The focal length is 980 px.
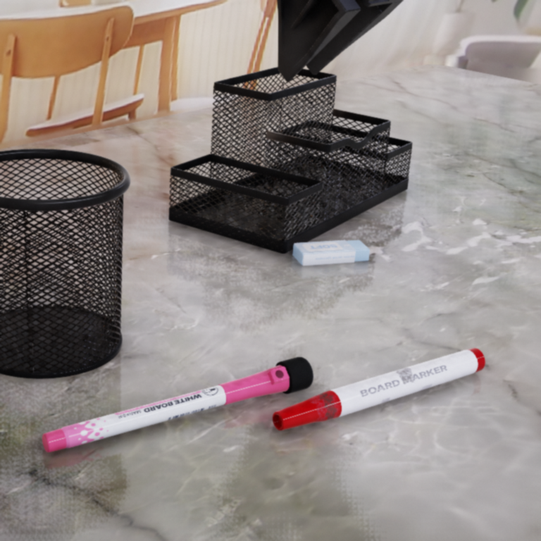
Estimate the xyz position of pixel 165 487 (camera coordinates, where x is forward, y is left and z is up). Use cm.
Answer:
(42.6, 4.5, -9.4)

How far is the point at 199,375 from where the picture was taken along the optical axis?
519 millimetres

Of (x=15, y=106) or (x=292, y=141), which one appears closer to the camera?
(x=292, y=141)

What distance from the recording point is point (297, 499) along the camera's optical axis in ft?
1.392

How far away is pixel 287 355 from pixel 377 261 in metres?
0.164

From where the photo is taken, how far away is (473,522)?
417 mm

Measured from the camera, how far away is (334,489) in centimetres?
43.3

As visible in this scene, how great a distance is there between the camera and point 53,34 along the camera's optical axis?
33.82 inches

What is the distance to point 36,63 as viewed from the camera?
86.2 centimetres

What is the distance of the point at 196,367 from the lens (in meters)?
0.528

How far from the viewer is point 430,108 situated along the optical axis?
115.0cm

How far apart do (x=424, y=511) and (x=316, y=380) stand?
0.390 feet

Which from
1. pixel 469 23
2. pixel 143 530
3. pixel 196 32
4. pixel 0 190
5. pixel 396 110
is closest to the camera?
pixel 143 530

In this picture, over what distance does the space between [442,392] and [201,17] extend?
0.632m

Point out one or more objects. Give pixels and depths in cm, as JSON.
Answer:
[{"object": "light blue small block", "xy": [339, 248], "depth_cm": 68.0}, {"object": "black mesh pen cup", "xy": [75, 351], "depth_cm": 50.8}, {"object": "black mesh desk organizer", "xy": [316, 206], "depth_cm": 71.2}, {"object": "white marker", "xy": [349, 400], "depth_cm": 48.3}]

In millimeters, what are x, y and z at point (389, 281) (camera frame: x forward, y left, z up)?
(656, -80, -7)

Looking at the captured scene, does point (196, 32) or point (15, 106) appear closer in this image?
point (15, 106)

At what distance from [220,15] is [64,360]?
63.0 centimetres
